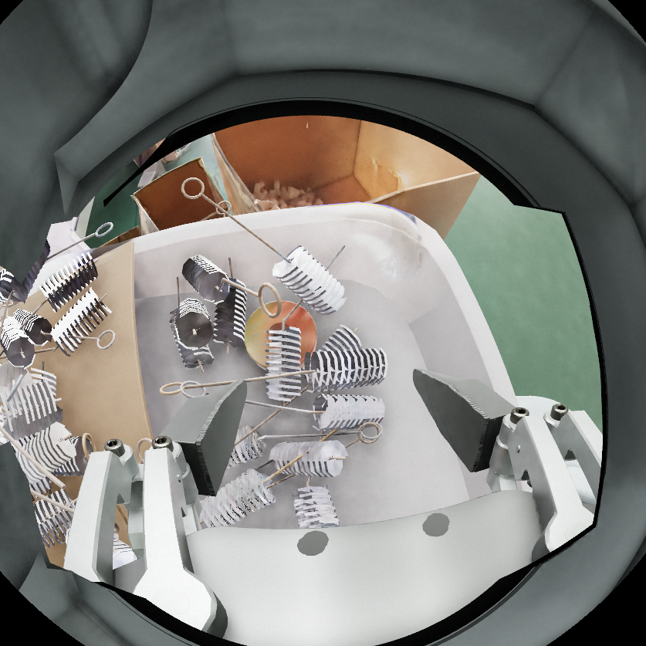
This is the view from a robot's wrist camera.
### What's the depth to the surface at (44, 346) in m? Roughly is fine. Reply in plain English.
It's about 0.13 m away.

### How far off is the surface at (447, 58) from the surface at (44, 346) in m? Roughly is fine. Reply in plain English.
Around 0.23 m, point to point.

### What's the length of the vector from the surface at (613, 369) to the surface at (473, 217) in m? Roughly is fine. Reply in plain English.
That's roughly 1.29 m.

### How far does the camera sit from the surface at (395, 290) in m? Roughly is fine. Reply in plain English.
The depth is 0.19 m.

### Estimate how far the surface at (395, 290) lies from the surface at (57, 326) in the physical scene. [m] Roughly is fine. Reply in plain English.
Approximately 0.22 m.

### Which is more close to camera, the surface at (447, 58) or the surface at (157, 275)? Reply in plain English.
The surface at (447, 58) is in front.

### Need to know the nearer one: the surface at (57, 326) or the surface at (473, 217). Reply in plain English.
The surface at (57, 326) is the nearer one.

